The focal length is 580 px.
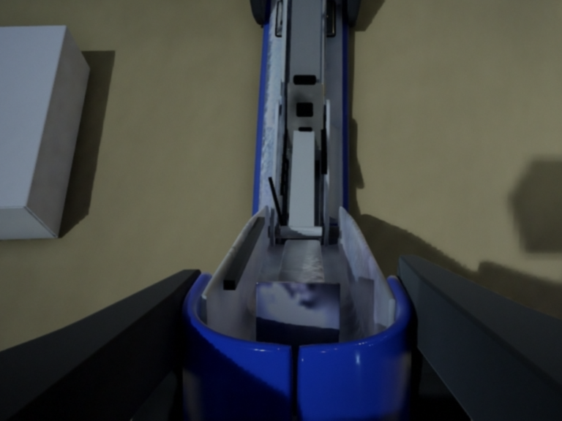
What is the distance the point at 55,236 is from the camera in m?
0.202

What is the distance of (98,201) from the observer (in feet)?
0.687

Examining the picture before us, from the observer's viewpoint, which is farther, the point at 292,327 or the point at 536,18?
the point at 536,18

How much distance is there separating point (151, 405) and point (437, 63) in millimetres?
191

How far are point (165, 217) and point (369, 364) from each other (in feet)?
0.498

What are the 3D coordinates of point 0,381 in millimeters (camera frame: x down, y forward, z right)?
(13, 44, -21)

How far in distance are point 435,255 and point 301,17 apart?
9.6 cm

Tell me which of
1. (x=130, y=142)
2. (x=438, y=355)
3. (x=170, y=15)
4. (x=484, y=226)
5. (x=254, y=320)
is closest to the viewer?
(x=438, y=355)

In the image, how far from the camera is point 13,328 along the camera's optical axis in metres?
0.190

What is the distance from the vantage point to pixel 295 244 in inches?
5.61

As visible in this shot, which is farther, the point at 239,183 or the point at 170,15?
the point at 170,15

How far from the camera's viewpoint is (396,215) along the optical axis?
0.658 ft

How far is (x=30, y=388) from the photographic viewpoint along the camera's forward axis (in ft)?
0.141

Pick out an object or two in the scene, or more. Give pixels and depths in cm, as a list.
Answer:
- white box (25, 156): 18.9 cm

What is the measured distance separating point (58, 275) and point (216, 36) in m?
0.115

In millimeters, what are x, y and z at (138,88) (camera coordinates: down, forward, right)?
(-48, 231, -56)

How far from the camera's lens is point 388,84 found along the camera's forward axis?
22.6 centimetres

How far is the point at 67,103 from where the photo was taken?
213 millimetres
